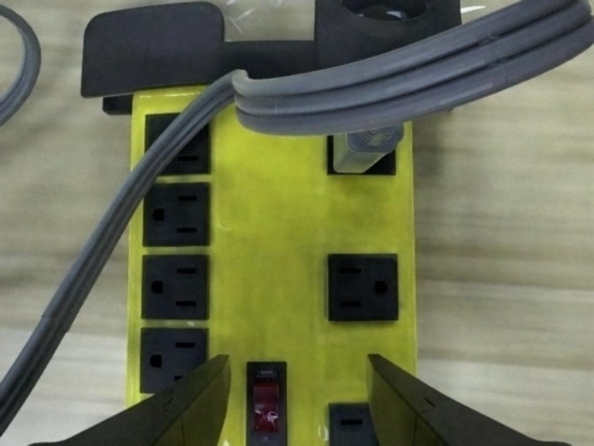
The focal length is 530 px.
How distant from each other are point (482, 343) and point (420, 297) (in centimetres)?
3.4

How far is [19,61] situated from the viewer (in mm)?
264

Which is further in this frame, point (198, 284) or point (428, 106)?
point (198, 284)

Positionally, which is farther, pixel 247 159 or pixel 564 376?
pixel 564 376

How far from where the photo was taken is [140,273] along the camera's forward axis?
215mm

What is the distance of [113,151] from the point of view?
0.846 feet

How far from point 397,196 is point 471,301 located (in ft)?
0.225

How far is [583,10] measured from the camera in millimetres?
73

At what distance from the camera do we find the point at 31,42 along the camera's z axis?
0.688ft

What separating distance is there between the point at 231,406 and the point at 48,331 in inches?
3.05

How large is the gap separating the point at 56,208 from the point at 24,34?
0.274ft

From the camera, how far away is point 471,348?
0.241m

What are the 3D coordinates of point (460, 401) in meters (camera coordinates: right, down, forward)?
(0.074, 0.080, 0.240)

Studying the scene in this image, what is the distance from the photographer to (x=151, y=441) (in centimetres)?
11.0

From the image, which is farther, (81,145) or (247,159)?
(81,145)

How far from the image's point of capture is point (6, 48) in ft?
0.869

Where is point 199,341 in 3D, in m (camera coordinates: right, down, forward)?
(-0.038, 0.046, 0.205)
